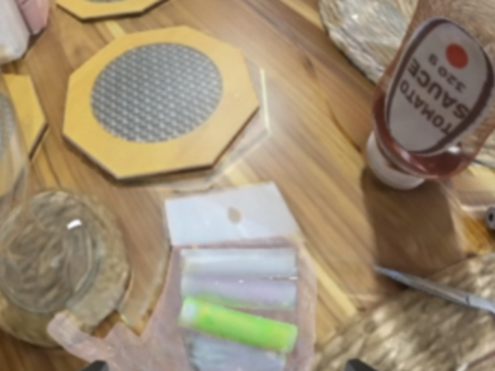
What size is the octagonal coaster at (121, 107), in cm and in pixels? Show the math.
True span ≈ 13.6 cm
Opposite edges: (63, 116), (254, 89)
Apparent span = √((254 − 63)² + (116 − 89)²) = 193 px
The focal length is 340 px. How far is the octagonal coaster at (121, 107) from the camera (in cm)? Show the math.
Depth = focal length × true span / apparent span = 340 × 13.6 / 193 = 24.0 cm
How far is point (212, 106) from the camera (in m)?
0.225
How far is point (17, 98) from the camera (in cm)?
23.2
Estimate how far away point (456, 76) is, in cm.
11.8
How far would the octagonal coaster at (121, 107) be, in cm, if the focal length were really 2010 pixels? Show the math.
Depth = focal length × true span / apparent span = 2010 × 13.6 / 193 = 141.6 cm
